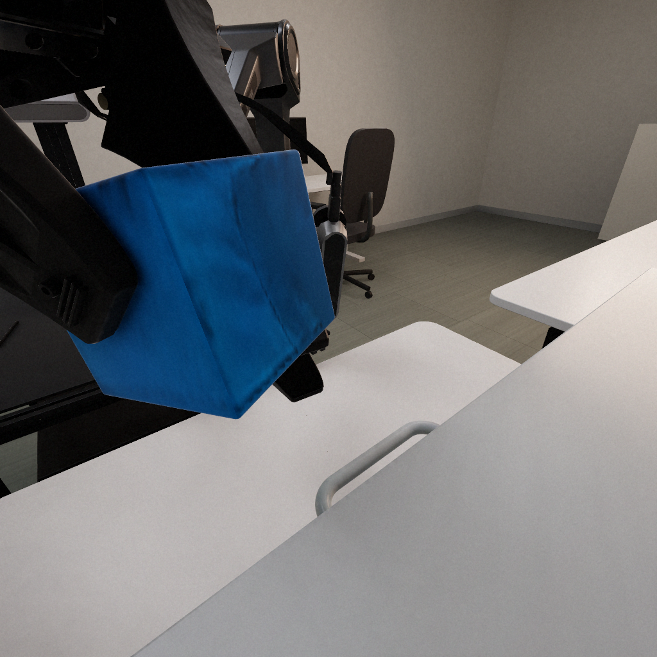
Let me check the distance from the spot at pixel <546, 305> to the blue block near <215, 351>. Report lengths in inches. Roughly 39.5 inches in a straight line.
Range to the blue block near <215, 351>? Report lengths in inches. It's 2.6 inches away.
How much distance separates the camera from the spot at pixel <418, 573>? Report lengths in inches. Approximately 2.4 inches.
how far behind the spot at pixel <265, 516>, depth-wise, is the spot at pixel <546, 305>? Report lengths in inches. Around 18.5 inches deeper.
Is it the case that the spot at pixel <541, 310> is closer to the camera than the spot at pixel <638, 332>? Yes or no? No
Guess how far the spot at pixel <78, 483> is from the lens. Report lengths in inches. Estimated at 18.2 inches.
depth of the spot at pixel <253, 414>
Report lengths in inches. About 22.4 inches from the camera.
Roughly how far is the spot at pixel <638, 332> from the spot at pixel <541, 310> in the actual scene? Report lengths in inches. My estimate is 33.2 inches.
